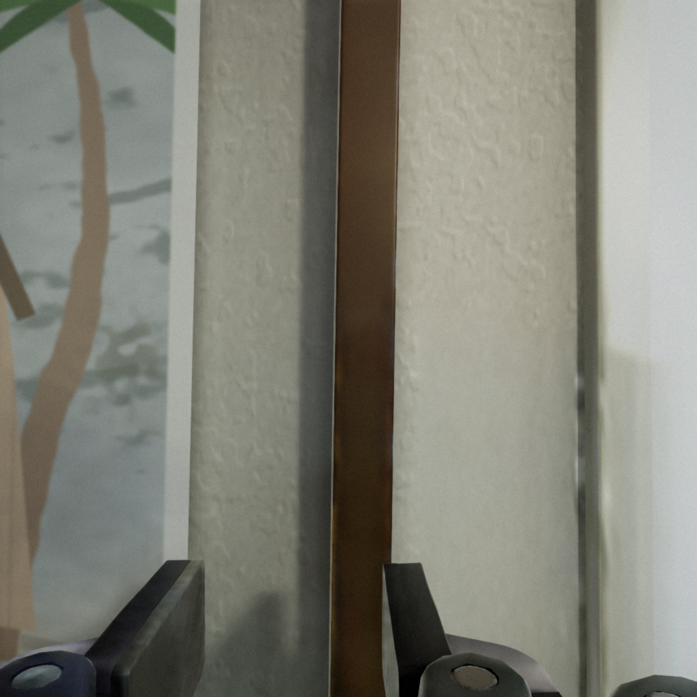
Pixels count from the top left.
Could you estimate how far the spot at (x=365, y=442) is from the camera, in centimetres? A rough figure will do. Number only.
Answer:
15
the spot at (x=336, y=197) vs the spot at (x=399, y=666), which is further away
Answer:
spot at (x=336, y=197)
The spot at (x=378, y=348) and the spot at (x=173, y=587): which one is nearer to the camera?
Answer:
spot at (x=173, y=587)
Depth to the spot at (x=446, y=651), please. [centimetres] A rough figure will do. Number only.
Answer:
7
